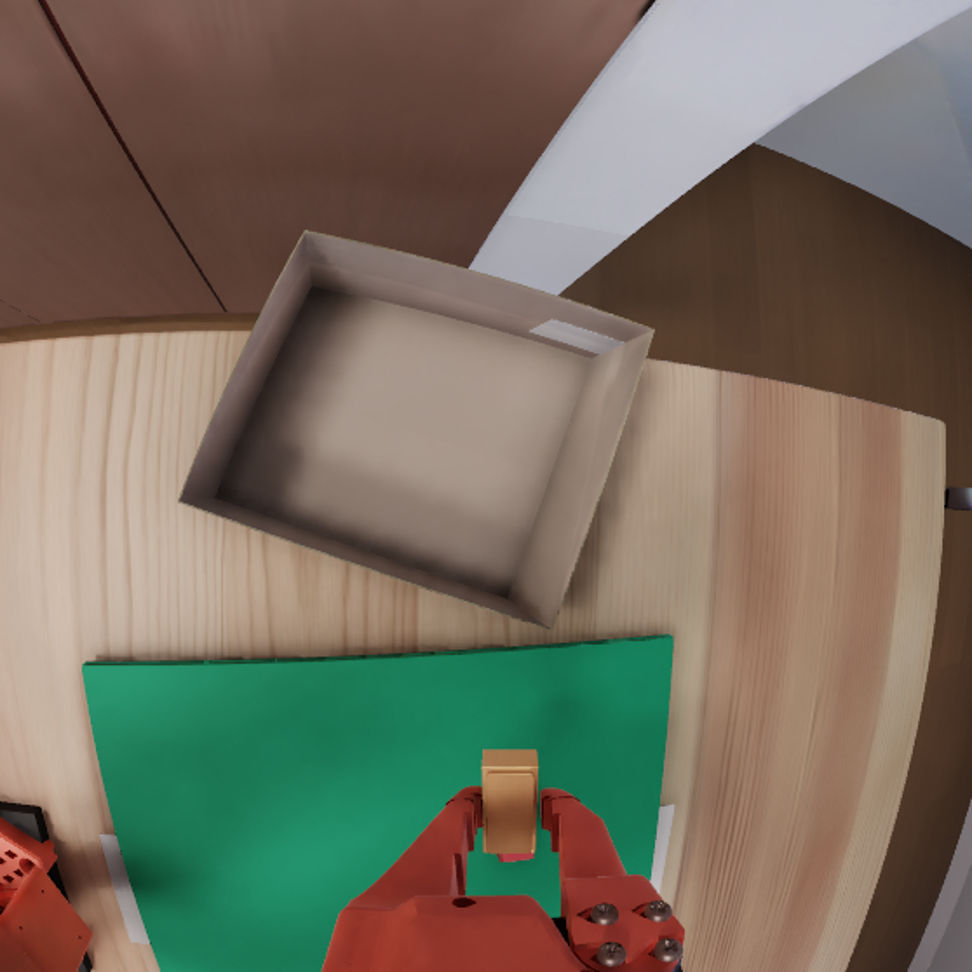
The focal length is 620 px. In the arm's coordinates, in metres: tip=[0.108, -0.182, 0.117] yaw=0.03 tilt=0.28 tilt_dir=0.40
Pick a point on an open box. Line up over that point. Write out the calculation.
Open box: pixel (492, 493)
Spot straight below the gripper: (481, 711)
Offset right in the image ~ 0.006 m
Offset up in the image ~ 0.088 m
Image right, in the arm's axes = (cos(yaw), sin(yaw)) = (cos(0.03), sin(0.03)) = (1.000, 0.030)
Image up, in the arm's axes = (-sin(yaw), cos(yaw)) = (-0.030, 1.000)
Move = offset right * image right + offset up * image up = 0.006 * (1.000, 0.030) + 0.088 * (-0.030, 1.000) = (0.003, 0.088) m
Target = tip + move = (0.108, -0.182) + (0.003, 0.088) = (0.111, -0.094) m
Distance to move = sqrt(0.003**2 + 0.088**2) = 0.088 m
Lined up before moving (within 0.02 m)? 0.088 >= 0.02, so no
